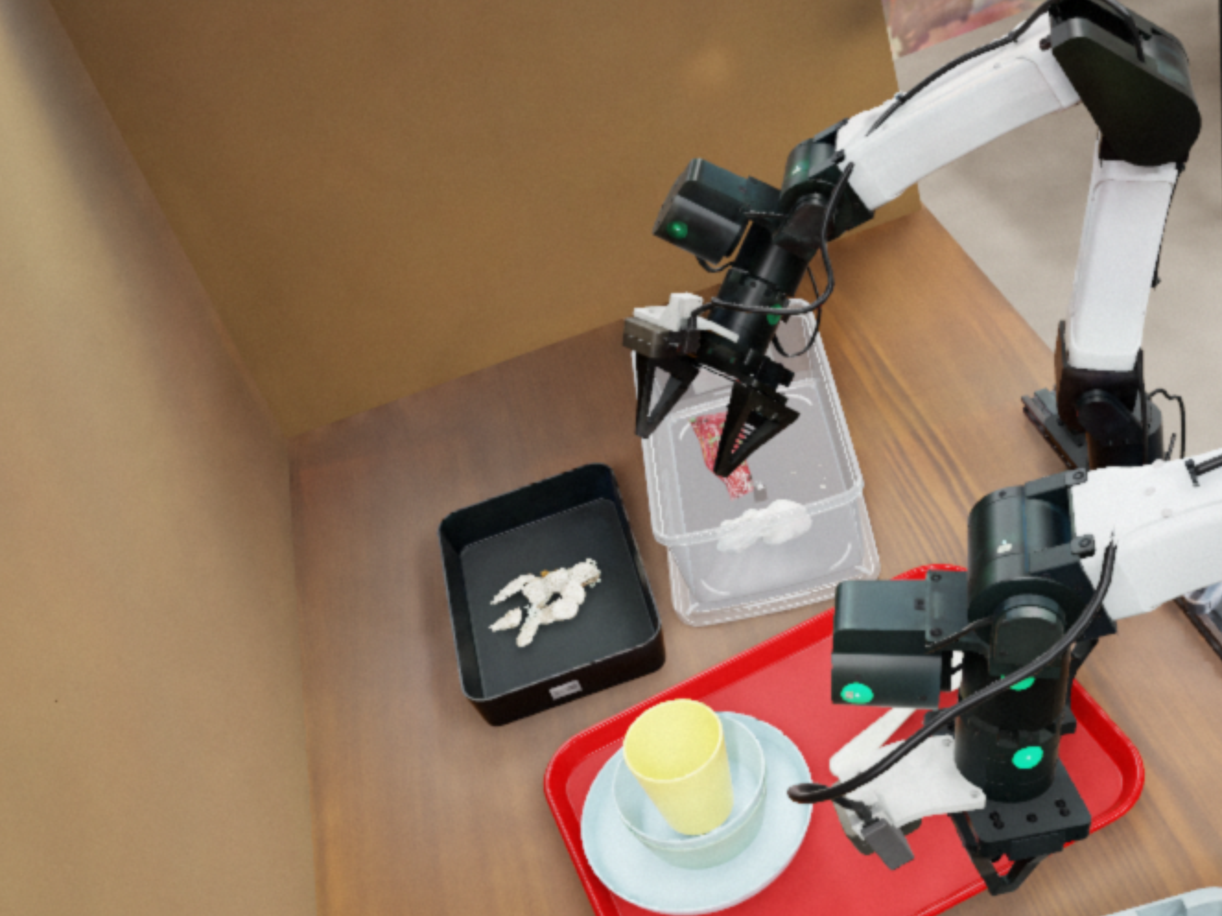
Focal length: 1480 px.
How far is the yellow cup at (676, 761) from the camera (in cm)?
111.6
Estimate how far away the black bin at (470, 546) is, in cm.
139.2
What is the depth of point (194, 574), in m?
1.213
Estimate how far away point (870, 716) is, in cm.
120.2
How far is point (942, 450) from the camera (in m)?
1.426
